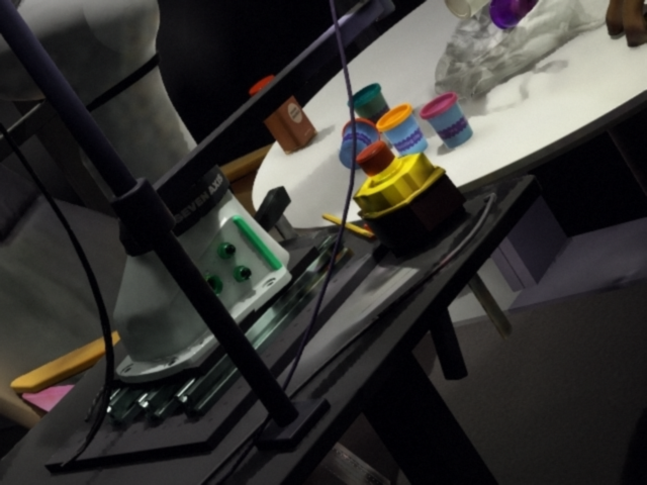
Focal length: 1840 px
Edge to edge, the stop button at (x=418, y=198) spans 0.12 metres.
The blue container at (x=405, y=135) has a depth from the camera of 2.28 metres.
